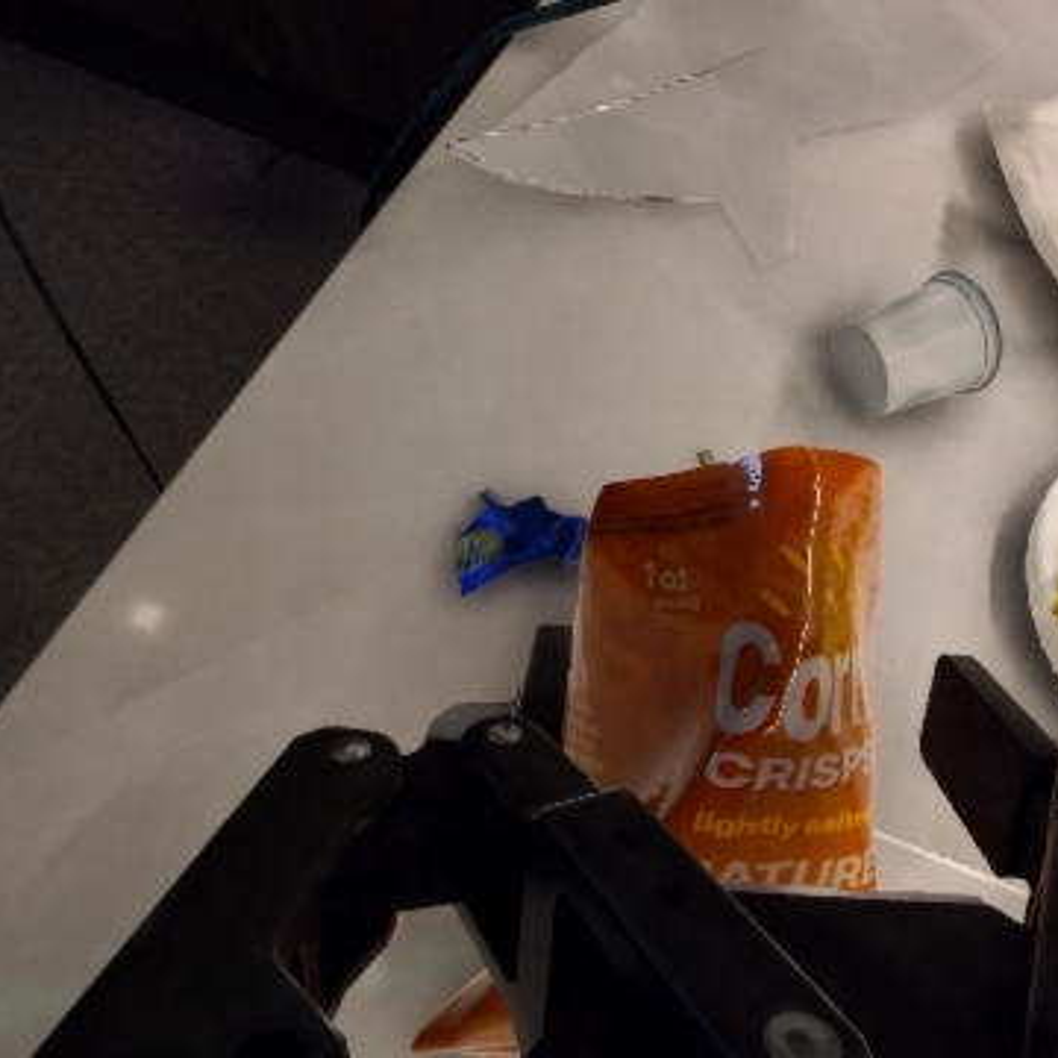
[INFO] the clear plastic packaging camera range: 16.6 inches
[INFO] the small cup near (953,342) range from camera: 12.4 inches
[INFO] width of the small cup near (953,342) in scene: 1.6 inches
